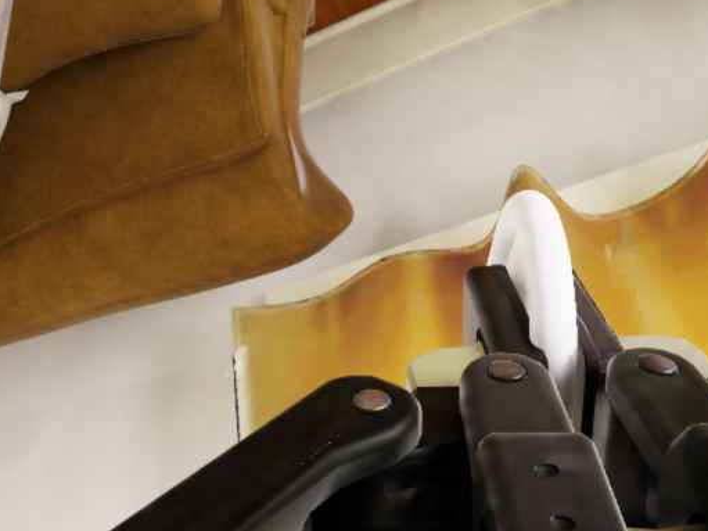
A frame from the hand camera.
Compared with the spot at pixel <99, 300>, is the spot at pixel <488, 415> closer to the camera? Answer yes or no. yes
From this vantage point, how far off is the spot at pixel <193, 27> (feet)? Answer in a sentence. It's roughly 4.8 ft from the lens.
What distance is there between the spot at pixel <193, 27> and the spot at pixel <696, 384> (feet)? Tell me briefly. Best guess: 4.7 ft.
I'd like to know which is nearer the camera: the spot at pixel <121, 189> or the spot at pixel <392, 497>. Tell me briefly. The spot at pixel <392, 497>.
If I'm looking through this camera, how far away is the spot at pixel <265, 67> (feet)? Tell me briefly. About 4.9 ft from the camera.
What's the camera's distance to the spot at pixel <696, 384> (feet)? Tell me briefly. Roughly 0.4 ft.
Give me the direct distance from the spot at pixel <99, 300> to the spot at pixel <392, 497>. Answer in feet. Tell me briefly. Straight line: 4.9 ft.
